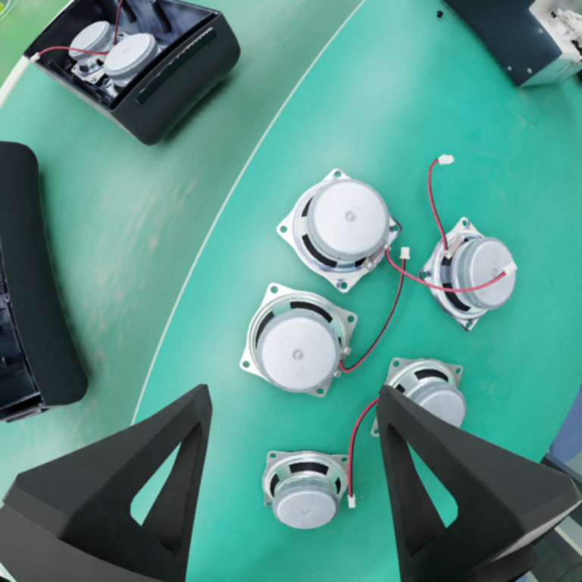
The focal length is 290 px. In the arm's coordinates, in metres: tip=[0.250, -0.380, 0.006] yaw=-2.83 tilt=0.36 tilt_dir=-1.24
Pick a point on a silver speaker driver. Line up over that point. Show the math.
Silver speaker driver: at (295, 321)
Going straight down, the gripper lands at: (294, 363)
Error right in the image ≈ 0.000 m
Error up in the image ≈ 0.023 m
Image right, in the arm's axes = (cos(yaw), sin(yaw)) = (cos(-2.83), sin(-2.83)) = (-0.952, -0.307)
Image up, in the arm's axes = (-sin(yaw), cos(yaw)) = (0.307, -0.952)
Move = error right × image right + error up × image up = 0.000 × (-0.952, -0.307) + 0.023 × (0.307, -0.952) = (0.007, -0.022) m
Target = tip + move = (0.250, -0.380) + (0.007, -0.022) = (0.257, -0.402) m
Distance to move = √(0.007² + (-0.022)²) = 0.023 m
Lined up already (within 0.02 m)? 0.023 ≥ 0.02, so no
